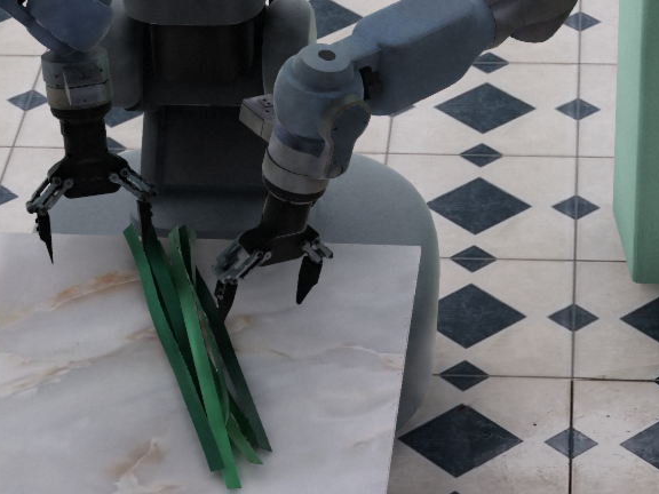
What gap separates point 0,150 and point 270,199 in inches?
61.40

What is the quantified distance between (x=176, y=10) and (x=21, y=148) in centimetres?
117.4

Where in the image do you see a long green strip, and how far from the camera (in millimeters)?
(180, 374), 3108 millimeters

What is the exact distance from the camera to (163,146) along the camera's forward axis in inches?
144.80

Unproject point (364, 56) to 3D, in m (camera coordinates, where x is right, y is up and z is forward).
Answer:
(0.037, 0.200, 2.923)

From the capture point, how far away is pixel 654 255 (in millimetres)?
4068

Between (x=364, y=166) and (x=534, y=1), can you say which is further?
(x=364, y=166)

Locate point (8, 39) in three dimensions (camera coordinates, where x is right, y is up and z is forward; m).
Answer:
(-0.551, 0.357, 4.791)

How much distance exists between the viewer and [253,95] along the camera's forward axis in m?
3.49

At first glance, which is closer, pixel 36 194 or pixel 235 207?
pixel 36 194

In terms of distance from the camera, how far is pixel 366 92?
294.7cm

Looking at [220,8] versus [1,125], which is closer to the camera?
[220,8]

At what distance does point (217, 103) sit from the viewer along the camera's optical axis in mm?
3498

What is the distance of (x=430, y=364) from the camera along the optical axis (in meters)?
3.76

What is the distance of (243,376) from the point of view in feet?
10.21

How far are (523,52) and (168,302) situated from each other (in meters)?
1.61

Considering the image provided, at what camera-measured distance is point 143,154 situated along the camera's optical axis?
144.23 inches

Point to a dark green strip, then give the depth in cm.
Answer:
(209,339), 312.9 cm

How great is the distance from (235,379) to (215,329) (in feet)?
0.32
